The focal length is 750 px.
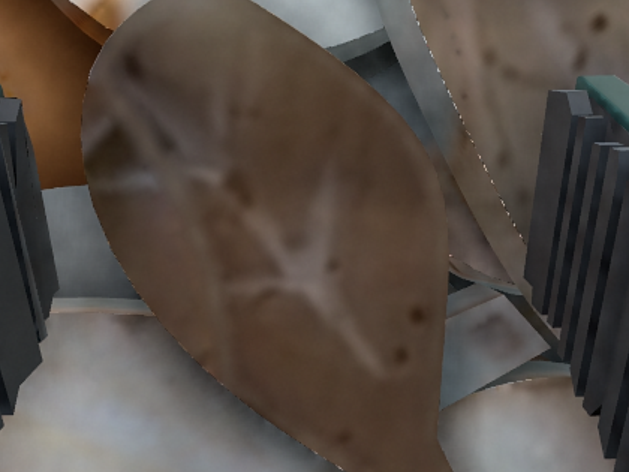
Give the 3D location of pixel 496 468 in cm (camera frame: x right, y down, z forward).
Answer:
(2.7, 3.5, 11.0)

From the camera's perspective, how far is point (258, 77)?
8.8cm

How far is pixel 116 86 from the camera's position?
0.280ft

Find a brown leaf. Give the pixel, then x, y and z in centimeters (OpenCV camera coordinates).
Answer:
[244, 258], at (-0.8, 0.3, 9.0)

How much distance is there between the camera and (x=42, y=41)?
0.402 feet

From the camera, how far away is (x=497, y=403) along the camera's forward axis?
0.109 metres

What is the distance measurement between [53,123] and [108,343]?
0.139 ft

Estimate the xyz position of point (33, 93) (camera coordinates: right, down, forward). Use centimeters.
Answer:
(-4.5, -2.3, 12.2)

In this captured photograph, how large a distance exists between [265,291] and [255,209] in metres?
0.010

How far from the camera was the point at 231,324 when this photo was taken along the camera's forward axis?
0.297 ft

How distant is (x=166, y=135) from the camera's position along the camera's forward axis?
0.284ft

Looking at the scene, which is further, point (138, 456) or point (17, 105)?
point (138, 456)

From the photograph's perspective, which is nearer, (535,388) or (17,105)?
(17,105)

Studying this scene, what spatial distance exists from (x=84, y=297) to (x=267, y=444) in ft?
0.112

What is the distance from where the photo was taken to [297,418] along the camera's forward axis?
93 mm

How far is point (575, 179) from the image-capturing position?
69 mm

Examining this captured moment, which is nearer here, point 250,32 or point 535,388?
point 250,32
